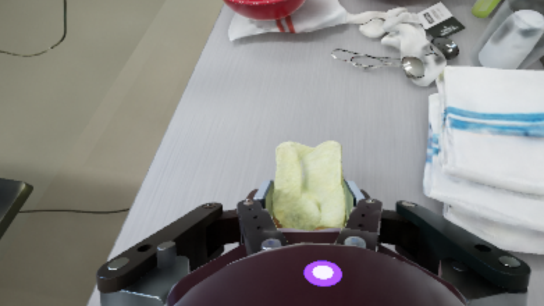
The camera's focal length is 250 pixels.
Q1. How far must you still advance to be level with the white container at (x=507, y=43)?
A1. 15.5 cm

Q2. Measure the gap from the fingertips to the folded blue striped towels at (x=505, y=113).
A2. 24.9 cm

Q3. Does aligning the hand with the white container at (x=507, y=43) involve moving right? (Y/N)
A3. Y

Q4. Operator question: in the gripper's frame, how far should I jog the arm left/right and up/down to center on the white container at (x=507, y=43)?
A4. right by 25.3 cm / up by 13.8 cm

